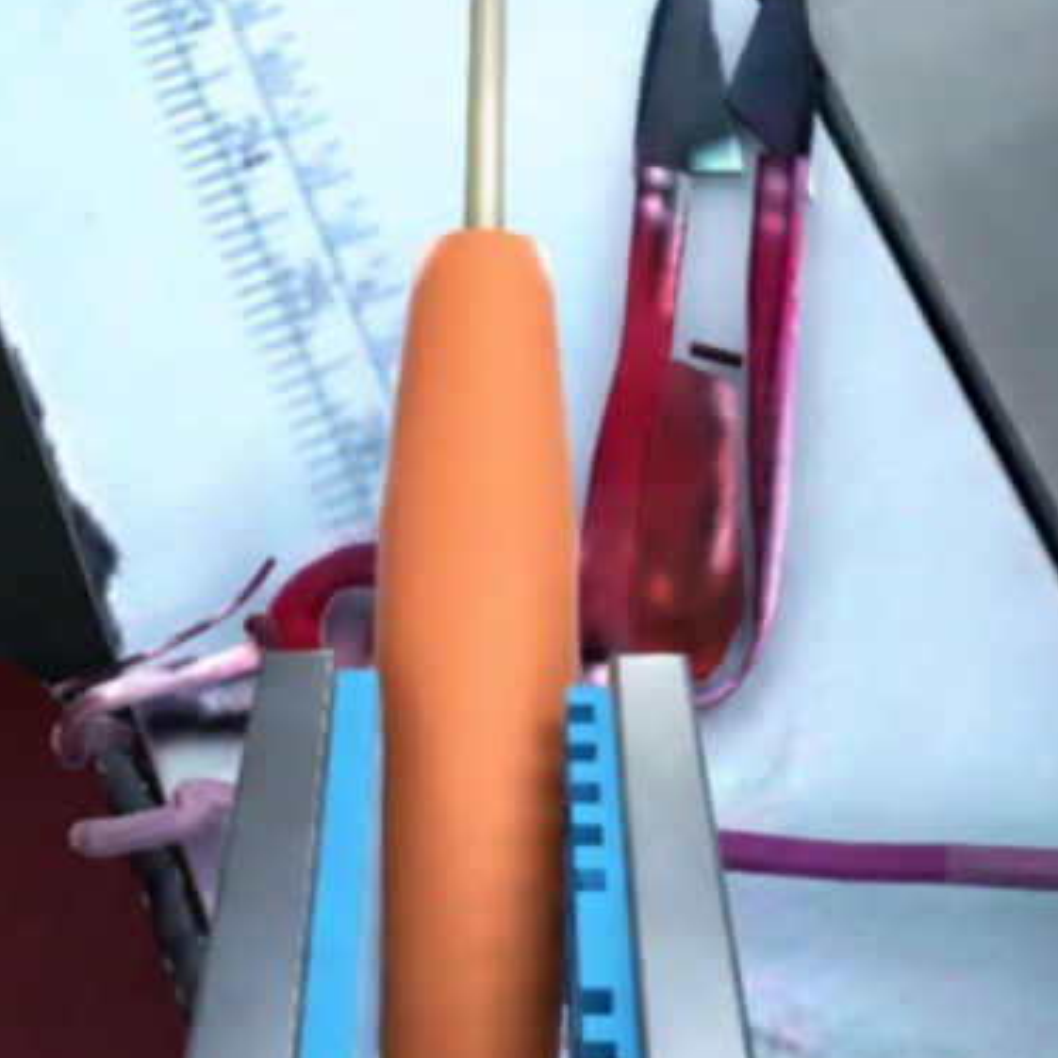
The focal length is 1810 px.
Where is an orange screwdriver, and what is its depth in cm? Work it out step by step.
Position in the image: (459, 490)
Edge pixels: (376, 537), (576, 537)
Apparent size = 576 - 376 = 200 px
Real size ≈ 1.6 cm
Depth = focal length · real size / apparent size = 1810 · 1.6 / 200 = 14.5 cm
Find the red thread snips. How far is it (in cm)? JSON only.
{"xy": [635, 584], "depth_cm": 23.7}
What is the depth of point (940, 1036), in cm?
22.6
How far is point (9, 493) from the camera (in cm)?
102.6
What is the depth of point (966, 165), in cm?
25.9
